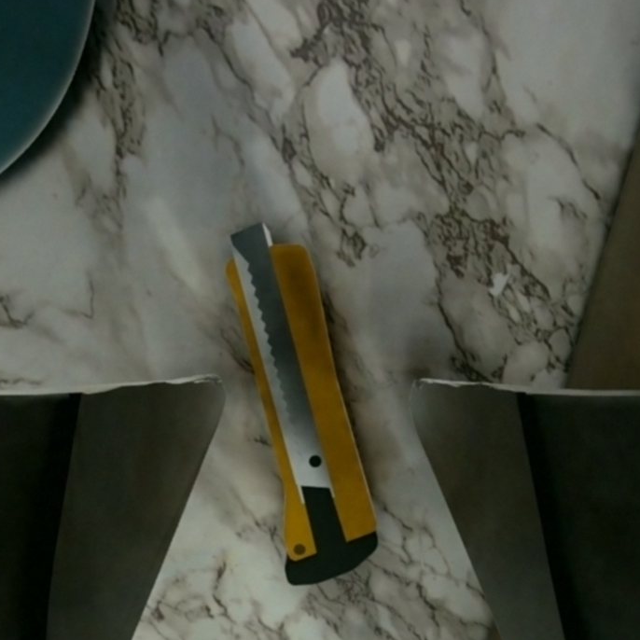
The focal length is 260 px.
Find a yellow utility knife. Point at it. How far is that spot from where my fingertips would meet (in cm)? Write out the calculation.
Where the fingertips would meet: pixel (317, 377), depth: about 8.6 cm
Yellow utility knife: pixel (286, 370), depth: about 8.9 cm
Forward = object depth - fingertip depth = 8.9 - 8.6 = 0.3 cm
Right of the fingertips: about -1.1 cm
Down from the fingertips: about -0.1 cm
Total distance = sqrt(forward^2 + right^2 + down^2) = sqrt(0.3^2 + (-1.1)^2 + (-0.1)^2) = 1.1 cm
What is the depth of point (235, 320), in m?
0.103
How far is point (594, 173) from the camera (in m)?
0.097
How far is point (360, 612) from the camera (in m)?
0.119
